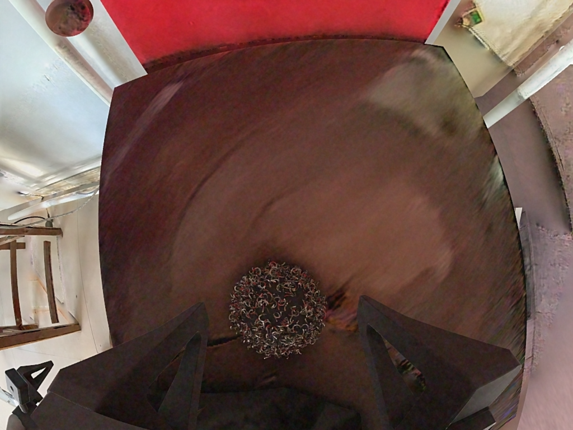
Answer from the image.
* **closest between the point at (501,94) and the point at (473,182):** The point at (473,182)
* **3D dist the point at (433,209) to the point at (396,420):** 0.144 metres
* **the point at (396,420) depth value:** 0.067 metres
